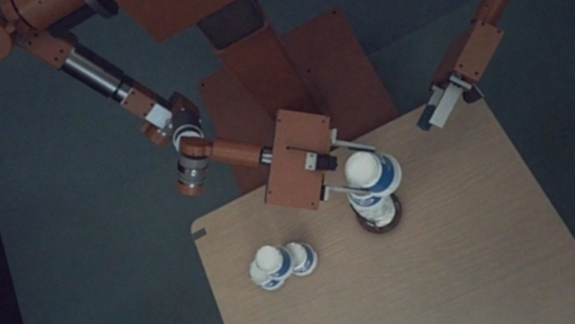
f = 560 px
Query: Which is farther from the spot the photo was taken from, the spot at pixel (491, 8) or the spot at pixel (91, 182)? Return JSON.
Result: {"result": "spot at pixel (91, 182)"}
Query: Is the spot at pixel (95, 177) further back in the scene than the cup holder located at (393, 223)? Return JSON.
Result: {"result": true}
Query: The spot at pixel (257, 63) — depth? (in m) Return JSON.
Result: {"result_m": 1.33}
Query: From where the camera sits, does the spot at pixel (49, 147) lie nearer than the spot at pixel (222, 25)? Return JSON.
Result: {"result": false}
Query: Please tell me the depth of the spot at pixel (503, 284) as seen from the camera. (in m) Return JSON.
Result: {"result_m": 1.25}
